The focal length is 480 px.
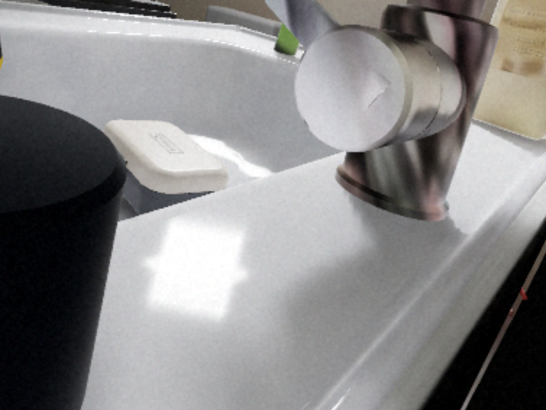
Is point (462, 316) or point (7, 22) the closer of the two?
point (462, 316)

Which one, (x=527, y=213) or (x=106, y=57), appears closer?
(x=527, y=213)

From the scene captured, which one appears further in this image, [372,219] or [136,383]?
[372,219]

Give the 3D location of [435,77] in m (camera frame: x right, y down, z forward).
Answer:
(0.059, -0.049, 0.187)

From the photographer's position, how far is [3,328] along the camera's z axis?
60 millimetres

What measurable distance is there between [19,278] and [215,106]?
593 mm

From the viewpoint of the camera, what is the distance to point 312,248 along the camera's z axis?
181 millimetres

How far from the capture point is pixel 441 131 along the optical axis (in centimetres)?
22.2

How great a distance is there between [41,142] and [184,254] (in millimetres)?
83

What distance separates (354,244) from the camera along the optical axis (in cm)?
19.4

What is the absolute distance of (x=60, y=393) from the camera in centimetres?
7.7

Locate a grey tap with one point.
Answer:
(385,76)

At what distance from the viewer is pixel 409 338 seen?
12.5 cm

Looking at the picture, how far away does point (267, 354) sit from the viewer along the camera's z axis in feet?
0.413

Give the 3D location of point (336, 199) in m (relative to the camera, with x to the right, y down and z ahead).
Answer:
(0.027, -0.004, 0.229)

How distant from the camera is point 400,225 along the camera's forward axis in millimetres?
223

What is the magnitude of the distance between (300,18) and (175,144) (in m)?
0.272

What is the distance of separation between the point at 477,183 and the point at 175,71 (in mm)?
401
